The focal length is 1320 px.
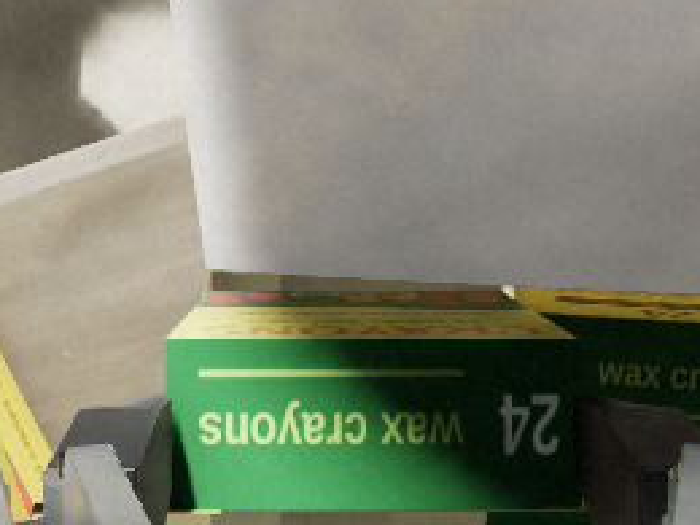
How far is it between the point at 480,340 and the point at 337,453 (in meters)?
0.030

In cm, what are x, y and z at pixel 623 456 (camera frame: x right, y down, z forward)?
(3.8, 2.7, 18.6)

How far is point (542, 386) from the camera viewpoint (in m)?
0.220

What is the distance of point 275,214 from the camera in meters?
0.297

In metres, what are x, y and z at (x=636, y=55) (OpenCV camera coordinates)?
(0.057, -0.041, 0.263)

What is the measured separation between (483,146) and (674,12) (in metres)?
0.049

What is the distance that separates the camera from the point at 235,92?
28.4 cm

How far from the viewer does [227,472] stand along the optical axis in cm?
21.7

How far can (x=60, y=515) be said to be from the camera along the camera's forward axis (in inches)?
6.46

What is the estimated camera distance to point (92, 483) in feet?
0.477

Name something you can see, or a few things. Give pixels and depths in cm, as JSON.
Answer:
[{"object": "crayon pack", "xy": [332, 399], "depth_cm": 21.8}]

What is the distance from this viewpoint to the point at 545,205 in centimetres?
28.8

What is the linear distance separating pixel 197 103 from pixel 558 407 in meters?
0.111

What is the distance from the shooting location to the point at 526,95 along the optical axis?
10.73 inches
